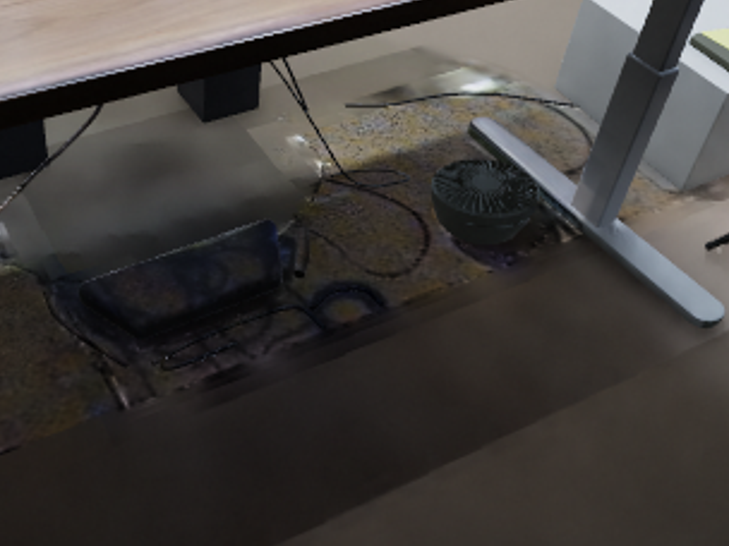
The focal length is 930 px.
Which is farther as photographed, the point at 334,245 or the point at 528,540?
the point at 334,245

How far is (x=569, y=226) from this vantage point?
6.396ft

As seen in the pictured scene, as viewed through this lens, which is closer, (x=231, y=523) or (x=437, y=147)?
(x=231, y=523)

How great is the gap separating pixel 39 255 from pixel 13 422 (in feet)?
1.245

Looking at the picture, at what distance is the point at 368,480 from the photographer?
4.783 ft

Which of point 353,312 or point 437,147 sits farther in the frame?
point 437,147

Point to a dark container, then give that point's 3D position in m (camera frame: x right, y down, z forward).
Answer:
(238, 262), at (-0.229, -0.020, 1.674)

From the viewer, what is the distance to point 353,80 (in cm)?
223.2

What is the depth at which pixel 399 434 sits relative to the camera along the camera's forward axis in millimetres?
1526

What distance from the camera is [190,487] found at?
1399 millimetres

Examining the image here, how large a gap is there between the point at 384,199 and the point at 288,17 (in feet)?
3.992

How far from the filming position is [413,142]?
208.4 centimetres

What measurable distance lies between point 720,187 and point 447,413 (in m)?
0.914

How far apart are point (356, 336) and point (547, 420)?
34.2cm

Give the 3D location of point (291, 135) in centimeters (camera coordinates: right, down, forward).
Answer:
(-16.3, -30.6, 204.7)

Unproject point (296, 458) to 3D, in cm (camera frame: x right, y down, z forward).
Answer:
(-10.9, 28.7, 146.4)

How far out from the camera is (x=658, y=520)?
58.67 inches

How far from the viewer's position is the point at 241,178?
192.0 centimetres
